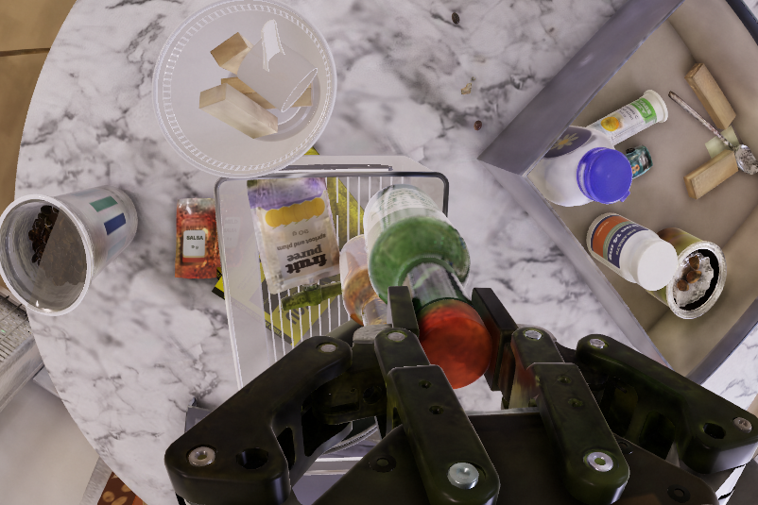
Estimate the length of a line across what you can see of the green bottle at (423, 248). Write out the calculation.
Actual span: about 4.6 cm
Opposite edges: (366, 254), (465, 244)
Span in pixels = sqrt((465 - 366)^2 + (254 - 244)^2) = 100 px
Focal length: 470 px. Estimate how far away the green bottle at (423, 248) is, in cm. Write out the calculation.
Depth = focal length * actual span / span in pixels = 470 * 4.6 / 100 = 21.6 cm
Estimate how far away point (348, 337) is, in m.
0.389
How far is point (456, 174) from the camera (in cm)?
42.2
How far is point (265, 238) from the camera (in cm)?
39.5
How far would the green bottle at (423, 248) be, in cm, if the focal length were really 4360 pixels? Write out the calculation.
Depth = focal length * actual span / span in pixels = 4360 * 4.6 / 100 = 200.6 cm
